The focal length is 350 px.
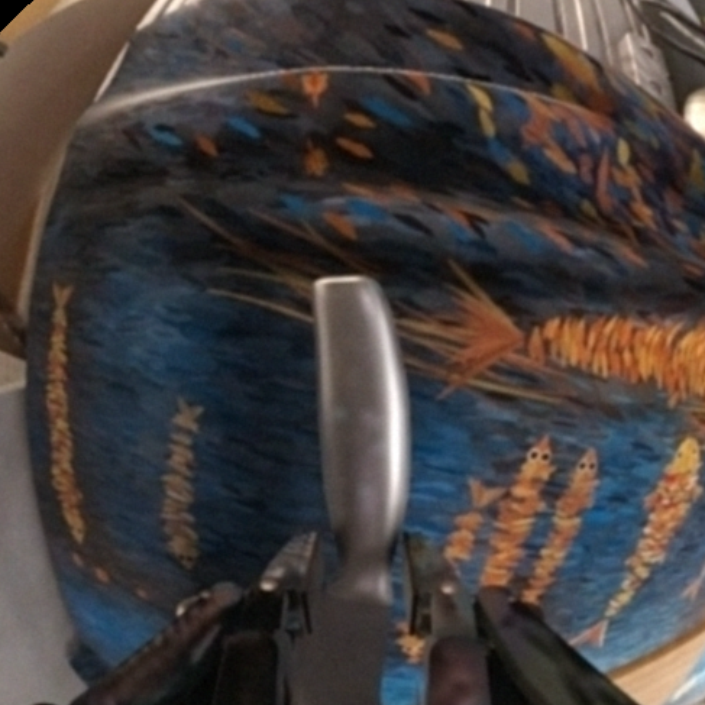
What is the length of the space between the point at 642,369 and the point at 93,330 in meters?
0.339

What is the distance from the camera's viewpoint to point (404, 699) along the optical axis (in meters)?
0.184

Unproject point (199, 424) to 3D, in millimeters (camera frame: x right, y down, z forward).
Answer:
(-85, 38, 175)

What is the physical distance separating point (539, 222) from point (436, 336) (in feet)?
0.251

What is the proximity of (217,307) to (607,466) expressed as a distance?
0.799ft

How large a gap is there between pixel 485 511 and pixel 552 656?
0.132 meters

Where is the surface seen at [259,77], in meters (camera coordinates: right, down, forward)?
(-0.046, -0.132, 0.127)

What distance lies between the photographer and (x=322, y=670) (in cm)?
12.2

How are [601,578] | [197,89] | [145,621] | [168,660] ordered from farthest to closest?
[145,621], [601,578], [197,89], [168,660]

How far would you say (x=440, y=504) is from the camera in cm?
17.1

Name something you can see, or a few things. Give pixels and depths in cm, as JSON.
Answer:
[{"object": "wooden cutting board", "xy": [626, 675], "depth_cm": 15.7}]

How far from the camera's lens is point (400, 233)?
0.145m

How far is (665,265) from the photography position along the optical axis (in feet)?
0.397

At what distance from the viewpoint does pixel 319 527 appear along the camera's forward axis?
0.575 ft

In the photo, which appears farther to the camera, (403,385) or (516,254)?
(516,254)

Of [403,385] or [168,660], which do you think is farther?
[403,385]

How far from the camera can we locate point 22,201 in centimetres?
24.0

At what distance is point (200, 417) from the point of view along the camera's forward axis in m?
0.175
